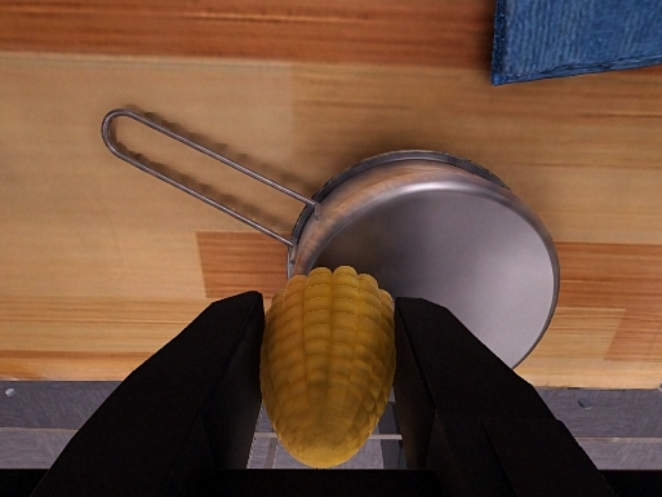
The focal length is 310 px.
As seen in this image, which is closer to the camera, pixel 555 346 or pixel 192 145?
pixel 192 145

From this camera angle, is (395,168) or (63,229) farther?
(63,229)

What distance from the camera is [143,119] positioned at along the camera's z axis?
106mm

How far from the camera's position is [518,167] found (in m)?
0.113

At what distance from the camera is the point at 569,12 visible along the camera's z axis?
0.089 metres

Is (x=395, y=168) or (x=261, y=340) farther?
(x=395, y=168)

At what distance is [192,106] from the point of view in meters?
0.108

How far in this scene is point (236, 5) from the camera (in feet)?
0.315

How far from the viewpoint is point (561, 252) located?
0.126 metres

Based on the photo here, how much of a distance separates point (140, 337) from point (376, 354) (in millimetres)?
131

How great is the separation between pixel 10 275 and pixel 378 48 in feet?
0.565

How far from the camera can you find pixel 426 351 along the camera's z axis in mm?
53

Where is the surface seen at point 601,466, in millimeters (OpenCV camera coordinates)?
(977, 784, 1100)

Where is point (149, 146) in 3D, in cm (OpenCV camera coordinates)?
(-6.5, -3.6, 11.3)

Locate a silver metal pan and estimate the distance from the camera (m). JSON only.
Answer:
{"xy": [422, 200], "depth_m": 0.089}

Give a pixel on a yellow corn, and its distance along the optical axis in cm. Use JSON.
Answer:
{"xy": [340, 376], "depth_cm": 5.6}

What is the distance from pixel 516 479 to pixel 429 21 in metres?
0.115

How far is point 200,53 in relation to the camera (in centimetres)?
10.1

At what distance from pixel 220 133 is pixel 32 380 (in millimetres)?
159
